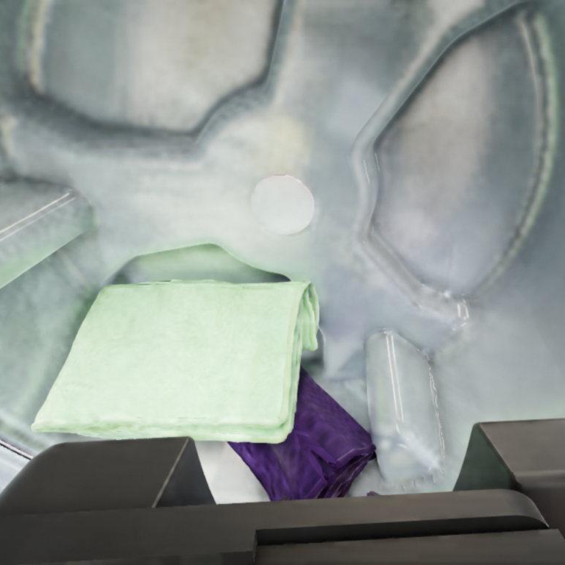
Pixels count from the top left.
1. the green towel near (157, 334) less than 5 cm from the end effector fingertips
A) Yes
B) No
B
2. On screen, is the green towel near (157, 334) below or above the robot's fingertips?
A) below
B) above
B
